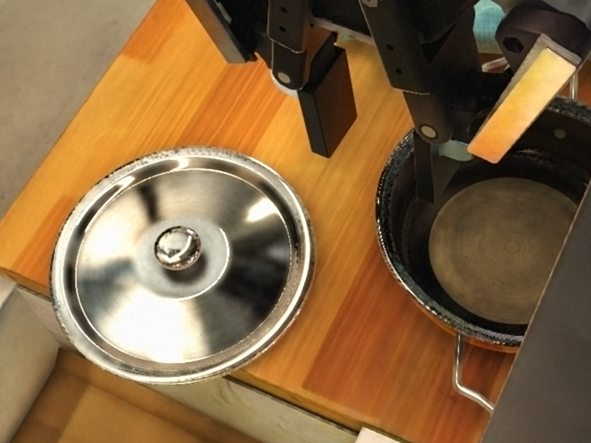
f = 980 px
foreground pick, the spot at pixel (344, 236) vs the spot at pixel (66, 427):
The spot at pixel (344, 236).
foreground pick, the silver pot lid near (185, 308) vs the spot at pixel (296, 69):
The spot at pixel (296, 69).
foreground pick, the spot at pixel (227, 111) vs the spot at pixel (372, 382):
The spot at pixel (372, 382).
